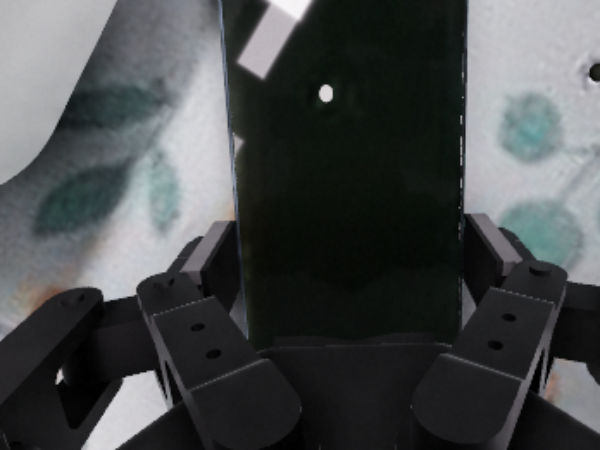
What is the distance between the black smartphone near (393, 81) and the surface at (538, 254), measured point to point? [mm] 77
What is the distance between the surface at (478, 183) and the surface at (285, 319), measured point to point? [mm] 78
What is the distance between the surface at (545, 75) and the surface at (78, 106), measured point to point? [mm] 148
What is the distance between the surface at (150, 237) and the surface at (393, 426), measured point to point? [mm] 115
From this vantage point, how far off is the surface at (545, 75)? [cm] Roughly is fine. 14
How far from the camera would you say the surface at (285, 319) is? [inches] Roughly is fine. 6
